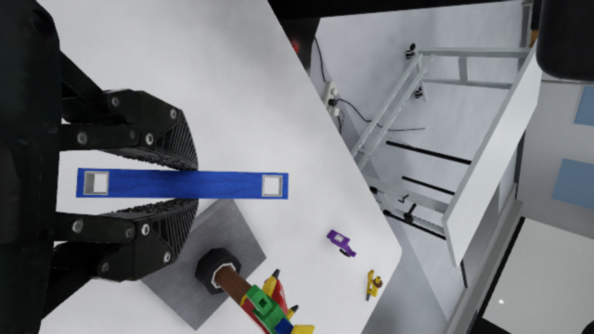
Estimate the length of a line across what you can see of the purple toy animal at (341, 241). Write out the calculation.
Physical size ≈ 6.2 cm
Edges: (330, 230), (355, 255)
Size in the image = √((355 − 330)² + (255 − 230)²) = 35 px
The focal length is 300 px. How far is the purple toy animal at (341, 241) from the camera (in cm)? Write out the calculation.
Depth = focal length × physical size ÷ size in the image = 300 × 6.2 ÷ 35 = 53.1 cm
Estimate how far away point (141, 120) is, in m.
0.124
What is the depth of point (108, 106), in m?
0.105
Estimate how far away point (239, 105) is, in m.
0.344
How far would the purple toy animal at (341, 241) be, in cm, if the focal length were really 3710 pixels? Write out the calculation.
Depth = focal length × physical size ÷ size in the image = 3710 × 6.2 ÷ 35 = 657.2 cm
